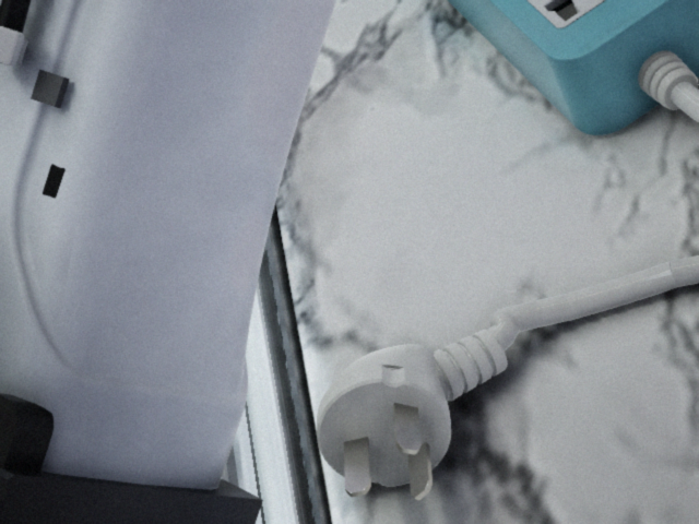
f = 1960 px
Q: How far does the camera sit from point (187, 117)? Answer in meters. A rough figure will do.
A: Roughly 0.34 m from the viewpoint.
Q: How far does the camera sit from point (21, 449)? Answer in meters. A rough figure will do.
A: Roughly 0.32 m from the viewpoint.
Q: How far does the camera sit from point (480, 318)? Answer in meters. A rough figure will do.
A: Roughly 0.52 m from the viewpoint.
